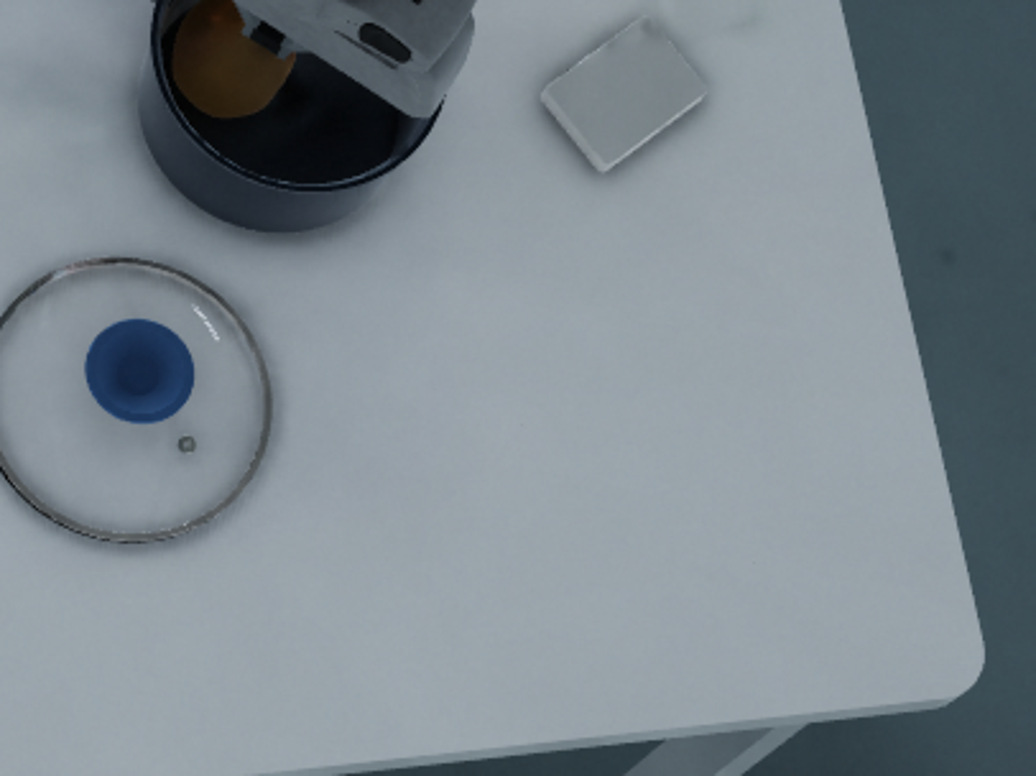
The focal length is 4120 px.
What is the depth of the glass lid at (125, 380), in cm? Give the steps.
Actual span ≈ 16.7 cm
Opposite edges: (125, 258), (125, 543)
Span in the image = 543 − 258 = 285 px
Depth = focal length × actual span ÷ span in the image = 4120 × 16.7 ÷ 285 = 241.4 cm
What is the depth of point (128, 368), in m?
2.264
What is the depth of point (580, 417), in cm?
235.6
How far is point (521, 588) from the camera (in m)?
2.310
